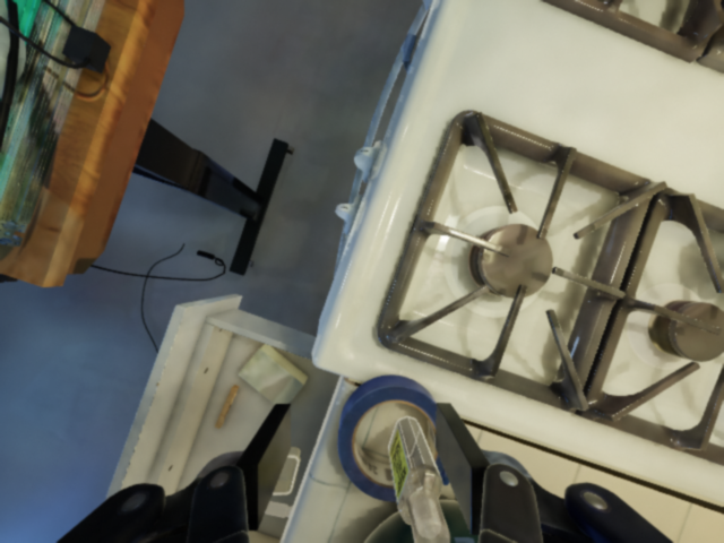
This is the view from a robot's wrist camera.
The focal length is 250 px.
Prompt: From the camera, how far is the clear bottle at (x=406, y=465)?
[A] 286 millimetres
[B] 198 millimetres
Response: B

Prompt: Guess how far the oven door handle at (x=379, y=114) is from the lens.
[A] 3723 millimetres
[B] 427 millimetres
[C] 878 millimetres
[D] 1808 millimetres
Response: B

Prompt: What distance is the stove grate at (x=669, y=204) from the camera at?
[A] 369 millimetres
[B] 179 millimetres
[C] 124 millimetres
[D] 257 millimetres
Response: D

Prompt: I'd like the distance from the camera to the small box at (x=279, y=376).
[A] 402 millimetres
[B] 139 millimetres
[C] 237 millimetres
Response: A

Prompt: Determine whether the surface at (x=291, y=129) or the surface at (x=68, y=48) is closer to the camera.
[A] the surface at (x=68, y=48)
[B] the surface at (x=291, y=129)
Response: A

